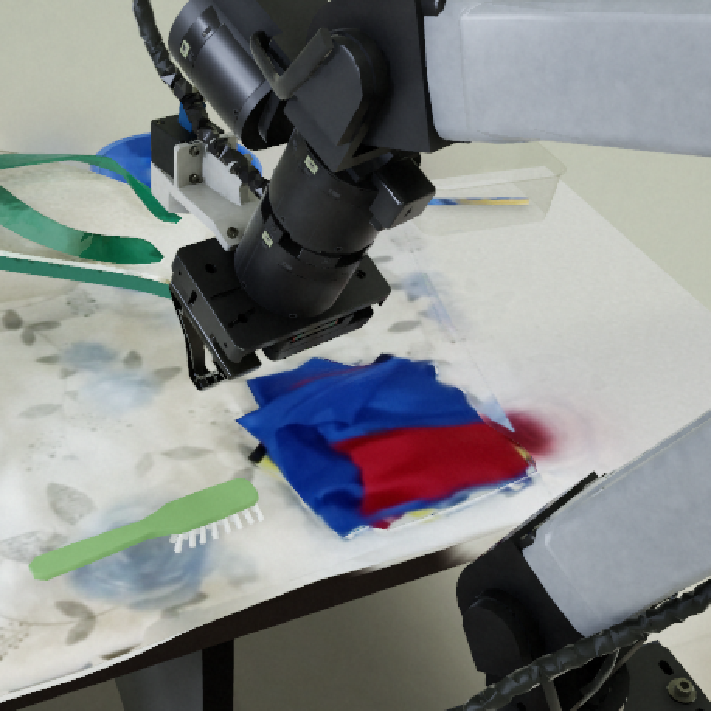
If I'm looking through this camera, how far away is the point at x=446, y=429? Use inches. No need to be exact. About 31 in.
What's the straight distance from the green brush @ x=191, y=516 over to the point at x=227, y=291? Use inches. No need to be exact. About 7 in.
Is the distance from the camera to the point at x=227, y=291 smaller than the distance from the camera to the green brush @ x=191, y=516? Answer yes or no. Yes.
